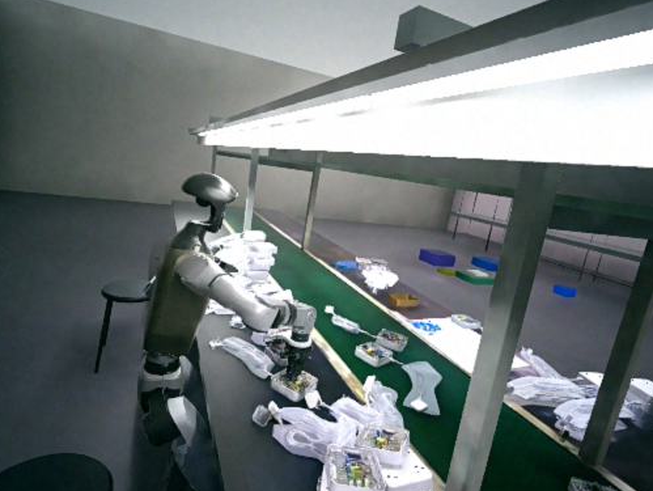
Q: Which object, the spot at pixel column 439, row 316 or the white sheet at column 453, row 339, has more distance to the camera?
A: spot at pixel column 439, row 316
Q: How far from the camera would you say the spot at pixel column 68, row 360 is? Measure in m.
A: 2.20
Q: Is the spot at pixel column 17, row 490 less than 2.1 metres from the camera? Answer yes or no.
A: Yes
